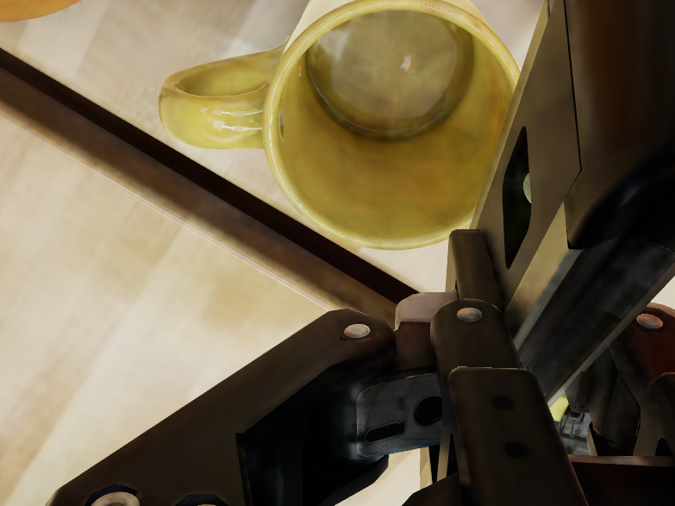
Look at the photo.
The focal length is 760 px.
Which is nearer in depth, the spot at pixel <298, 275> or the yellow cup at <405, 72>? It looks like the yellow cup at <405, 72> is nearer.
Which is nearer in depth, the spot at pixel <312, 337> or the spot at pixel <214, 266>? It looks like the spot at pixel <312, 337> is nearer.
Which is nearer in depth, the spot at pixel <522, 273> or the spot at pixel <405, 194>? It looks like the spot at pixel <522, 273> is nearer.
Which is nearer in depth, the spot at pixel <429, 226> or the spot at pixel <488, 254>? It looks like the spot at pixel <488, 254> is nearer.
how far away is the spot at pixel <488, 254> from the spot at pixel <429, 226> Roughly 12.4 centimeters in a straight line.
